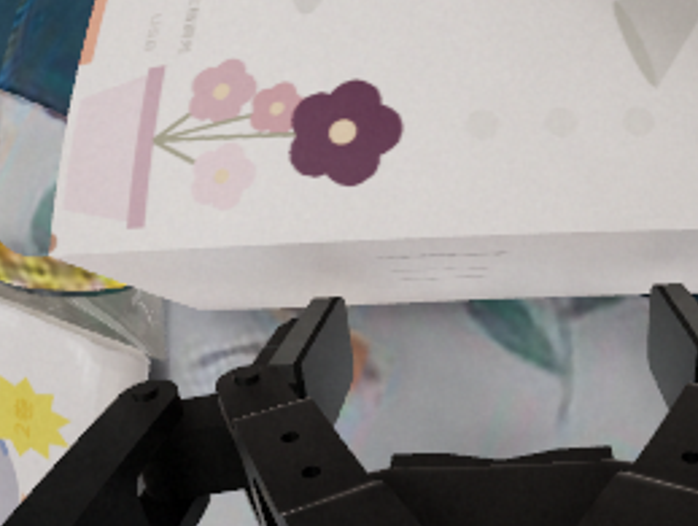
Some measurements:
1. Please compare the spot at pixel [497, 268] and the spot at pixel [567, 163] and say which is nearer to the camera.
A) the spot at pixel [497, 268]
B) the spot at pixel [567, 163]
B
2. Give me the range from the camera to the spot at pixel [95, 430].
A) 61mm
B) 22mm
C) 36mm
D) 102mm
D
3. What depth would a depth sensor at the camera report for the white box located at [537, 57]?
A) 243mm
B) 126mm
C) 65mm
B
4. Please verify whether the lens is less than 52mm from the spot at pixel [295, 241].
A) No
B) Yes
A
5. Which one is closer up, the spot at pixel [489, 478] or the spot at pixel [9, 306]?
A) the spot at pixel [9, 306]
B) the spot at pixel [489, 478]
B
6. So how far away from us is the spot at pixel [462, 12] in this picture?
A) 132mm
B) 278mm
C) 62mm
A
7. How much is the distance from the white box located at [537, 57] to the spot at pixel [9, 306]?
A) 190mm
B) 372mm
A
